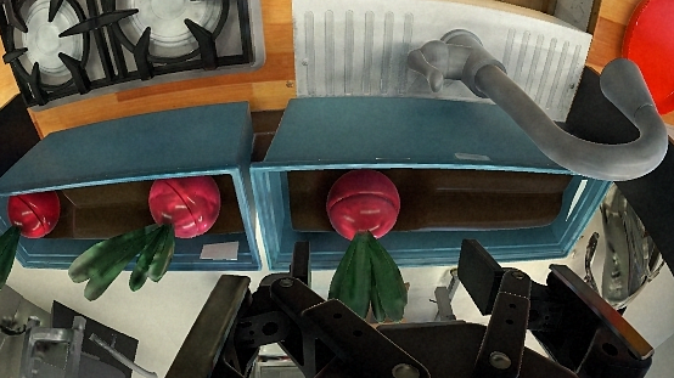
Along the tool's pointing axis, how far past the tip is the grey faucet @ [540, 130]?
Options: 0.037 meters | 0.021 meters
0.021 meters
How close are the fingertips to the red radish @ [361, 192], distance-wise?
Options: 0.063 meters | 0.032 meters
0.063 meters
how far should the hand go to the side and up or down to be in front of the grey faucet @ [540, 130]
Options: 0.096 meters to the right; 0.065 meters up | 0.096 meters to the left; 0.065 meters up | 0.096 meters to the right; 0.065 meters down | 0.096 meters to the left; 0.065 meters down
0.096 meters to the right; 0.065 meters up
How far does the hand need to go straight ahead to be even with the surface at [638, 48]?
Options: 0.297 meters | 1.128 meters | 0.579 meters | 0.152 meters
0.152 meters
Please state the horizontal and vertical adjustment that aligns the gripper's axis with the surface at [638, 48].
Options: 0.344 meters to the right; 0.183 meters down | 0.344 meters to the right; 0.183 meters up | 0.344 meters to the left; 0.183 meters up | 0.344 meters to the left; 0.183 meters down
0.344 meters to the right; 0.183 meters up
